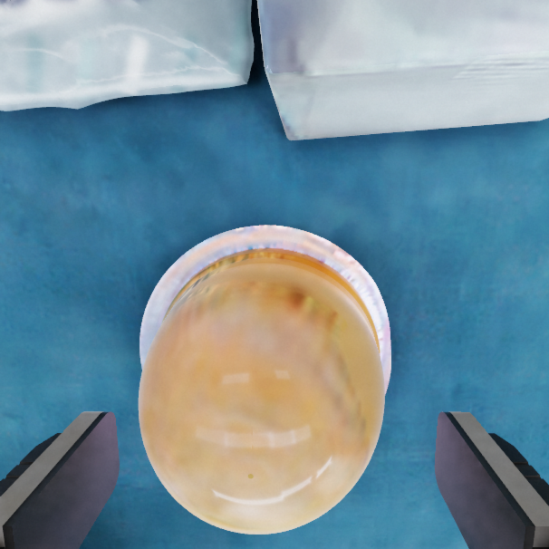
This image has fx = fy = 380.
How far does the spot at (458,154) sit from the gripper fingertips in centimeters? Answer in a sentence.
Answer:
From the fingertips, the distance to the spot at (458,154) comes to 10.2 cm.
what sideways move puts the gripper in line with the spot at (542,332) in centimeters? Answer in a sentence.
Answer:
The lateral offset of the spot at (542,332) from the gripper fingertips is 9.3 cm to the right.
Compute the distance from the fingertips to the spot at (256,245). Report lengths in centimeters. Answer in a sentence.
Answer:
Right now, the spot at (256,245) is 5.7 cm from the gripper tips.
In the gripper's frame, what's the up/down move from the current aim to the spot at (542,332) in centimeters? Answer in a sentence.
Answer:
In the gripper's frame, the spot at (542,332) sits relative to its pointing line, up or down, at 1.8 cm up.
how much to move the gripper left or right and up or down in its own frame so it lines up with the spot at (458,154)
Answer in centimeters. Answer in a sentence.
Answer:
Aligning the claw with the spot at (458,154) in the gripper frame takes 5.8 cm to the right and 7.8 cm up.
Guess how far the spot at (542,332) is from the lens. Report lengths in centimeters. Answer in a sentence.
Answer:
From where the picture was taken, the spot at (542,332) is about 13.4 cm away.
